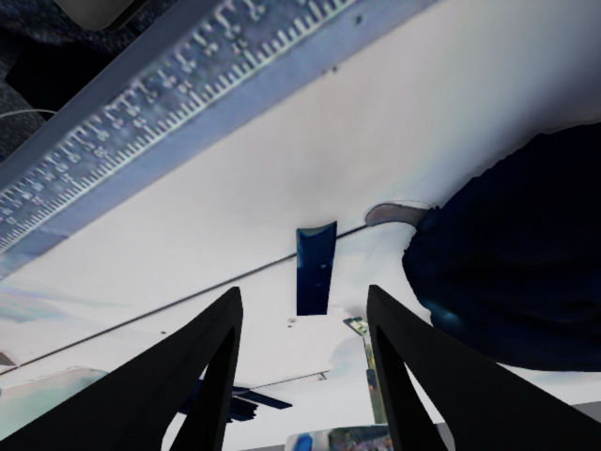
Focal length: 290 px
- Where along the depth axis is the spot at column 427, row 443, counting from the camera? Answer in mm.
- 81 mm.
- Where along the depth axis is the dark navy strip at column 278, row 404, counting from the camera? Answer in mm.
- 384 mm.
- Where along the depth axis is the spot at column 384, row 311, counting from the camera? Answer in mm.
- 90 mm.
